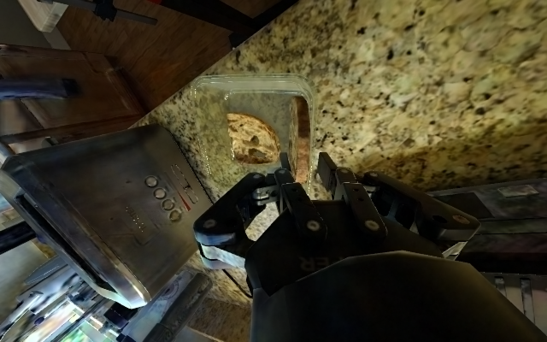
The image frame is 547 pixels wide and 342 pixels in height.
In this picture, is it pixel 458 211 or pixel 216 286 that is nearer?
pixel 458 211

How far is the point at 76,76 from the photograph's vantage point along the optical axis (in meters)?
1.25

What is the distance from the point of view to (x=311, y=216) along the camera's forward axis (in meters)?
0.08

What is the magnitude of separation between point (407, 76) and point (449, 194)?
0.438 ft

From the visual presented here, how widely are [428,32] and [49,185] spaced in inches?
16.81

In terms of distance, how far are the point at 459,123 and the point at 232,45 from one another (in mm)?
1238

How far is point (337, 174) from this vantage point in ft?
0.40

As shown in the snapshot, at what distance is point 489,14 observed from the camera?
0.14 metres

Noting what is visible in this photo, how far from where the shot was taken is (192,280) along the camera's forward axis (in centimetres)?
57.0

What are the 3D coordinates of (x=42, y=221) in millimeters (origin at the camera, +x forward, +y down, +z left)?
(280, 82, 372)

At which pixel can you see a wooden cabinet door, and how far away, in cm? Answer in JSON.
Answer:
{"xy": [100, 101], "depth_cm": 133.3}

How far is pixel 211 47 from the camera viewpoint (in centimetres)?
116.6

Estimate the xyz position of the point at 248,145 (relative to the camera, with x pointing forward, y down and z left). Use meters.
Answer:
(0.273, -0.040, 0.040)

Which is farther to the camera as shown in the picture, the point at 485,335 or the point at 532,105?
the point at 532,105

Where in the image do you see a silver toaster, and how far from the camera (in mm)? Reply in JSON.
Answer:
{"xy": [131, 207], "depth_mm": 257}

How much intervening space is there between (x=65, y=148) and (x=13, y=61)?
5.317 ft

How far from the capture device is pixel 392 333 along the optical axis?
29 mm

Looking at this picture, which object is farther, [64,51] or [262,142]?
[64,51]

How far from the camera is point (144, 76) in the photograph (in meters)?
1.50
